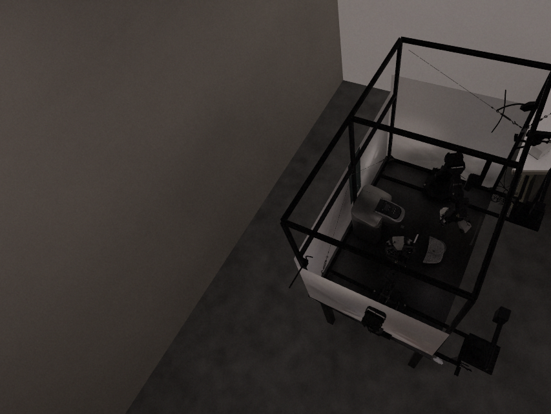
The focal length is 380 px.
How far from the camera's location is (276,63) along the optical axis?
3089 mm

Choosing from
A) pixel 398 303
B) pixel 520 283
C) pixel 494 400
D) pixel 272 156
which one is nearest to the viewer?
pixel 398 303

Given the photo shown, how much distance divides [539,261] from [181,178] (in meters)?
2.80

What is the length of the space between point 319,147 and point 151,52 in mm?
2256

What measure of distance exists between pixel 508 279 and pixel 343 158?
69.49 inches

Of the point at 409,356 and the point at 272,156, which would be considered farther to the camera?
the point at 272,156

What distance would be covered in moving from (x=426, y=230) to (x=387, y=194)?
41.0cm

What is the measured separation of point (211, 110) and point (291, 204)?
1299 millimetres

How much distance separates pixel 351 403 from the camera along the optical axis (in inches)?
108.37

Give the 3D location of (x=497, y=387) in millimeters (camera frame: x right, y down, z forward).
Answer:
(1527, 1241, 2619)

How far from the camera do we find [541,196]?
6.939 feet

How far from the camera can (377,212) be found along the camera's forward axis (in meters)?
2.29

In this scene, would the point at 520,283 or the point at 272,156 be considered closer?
the point at 520,283

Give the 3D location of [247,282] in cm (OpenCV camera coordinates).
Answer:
(-25.3, 66.7, 338.9)

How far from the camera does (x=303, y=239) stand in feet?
11.44

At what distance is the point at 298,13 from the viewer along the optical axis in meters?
3.10

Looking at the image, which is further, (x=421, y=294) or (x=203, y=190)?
(x=203, y=190)

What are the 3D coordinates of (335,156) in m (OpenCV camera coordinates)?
(0.608, -0.508, 3.873)

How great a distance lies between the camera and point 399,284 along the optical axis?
2371 millimetres

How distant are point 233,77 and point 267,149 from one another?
90.5 centimetres

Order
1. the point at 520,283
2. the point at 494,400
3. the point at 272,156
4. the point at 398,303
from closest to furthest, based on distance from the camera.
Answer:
the point at 398,303 < the point at 494,400 < the point at 520,283 < the point at 272,156

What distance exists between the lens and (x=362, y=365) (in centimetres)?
286.3

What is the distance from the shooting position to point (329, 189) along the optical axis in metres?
3.69
